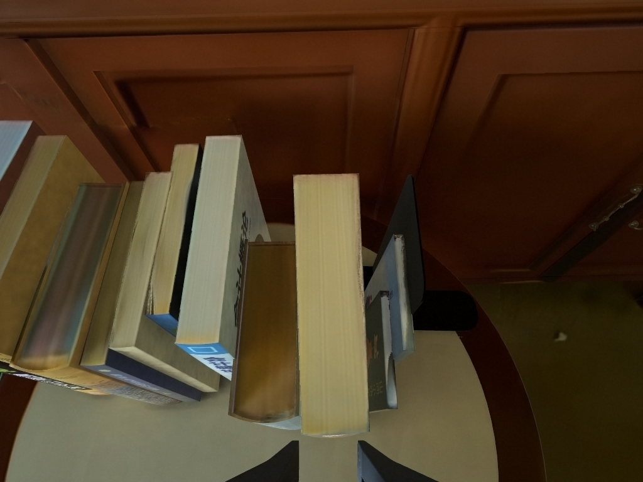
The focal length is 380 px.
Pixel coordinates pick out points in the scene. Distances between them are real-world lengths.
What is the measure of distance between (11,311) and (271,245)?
0.174m

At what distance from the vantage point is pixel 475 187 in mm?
549

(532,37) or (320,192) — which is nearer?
(320,192)

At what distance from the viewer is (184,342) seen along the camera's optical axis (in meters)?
0.223

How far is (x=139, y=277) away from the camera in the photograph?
0.264 m

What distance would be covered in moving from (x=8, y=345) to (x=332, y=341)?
204 millimetres

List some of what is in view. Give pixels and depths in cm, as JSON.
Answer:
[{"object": "cream book", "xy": [156, 348], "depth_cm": 27.2}, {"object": "white book", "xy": [230, 186], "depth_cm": 27.9}, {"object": "black bookend", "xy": [459, 308], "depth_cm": 46.9}]

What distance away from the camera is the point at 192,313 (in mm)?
231

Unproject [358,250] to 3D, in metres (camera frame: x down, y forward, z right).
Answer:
(0.006, 0.248, 0.024)

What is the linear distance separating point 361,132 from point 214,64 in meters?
0.185

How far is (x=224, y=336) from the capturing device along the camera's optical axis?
23.5 centimetres

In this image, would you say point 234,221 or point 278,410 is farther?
point 234,221

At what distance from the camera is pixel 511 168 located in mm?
513

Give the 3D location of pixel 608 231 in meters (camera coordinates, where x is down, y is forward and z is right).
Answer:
(-0.017, 0.655, 0.499)

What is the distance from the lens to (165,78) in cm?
40.3

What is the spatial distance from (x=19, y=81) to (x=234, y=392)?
378mm

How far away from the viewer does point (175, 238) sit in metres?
0.280

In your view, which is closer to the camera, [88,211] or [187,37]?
[88,211]
